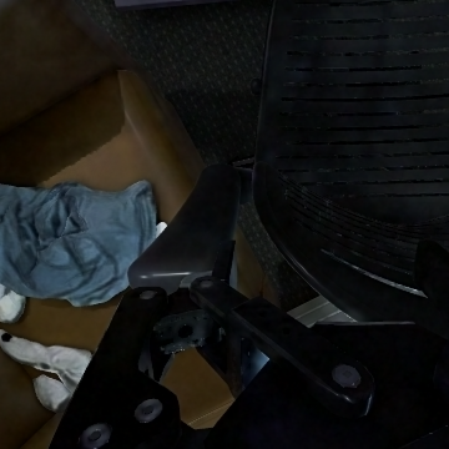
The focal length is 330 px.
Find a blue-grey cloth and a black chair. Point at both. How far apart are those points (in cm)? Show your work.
Blue-grey cloth: pixel (39, 238), depth ≈ 59.6 cm
Black chair: pixel (306, 237), depth ≈ 24.6 cm
Offset in the image plane ≈ 44.0 cm
Depth offset = 59.6 - 24.6 = 35.0 cm
Distance = √(offset in the image plane² + depth offset²) = √(44.0² + 35.0²) = 56.2 cm
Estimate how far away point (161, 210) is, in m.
0.640
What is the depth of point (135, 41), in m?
1.028
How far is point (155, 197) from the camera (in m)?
0.638
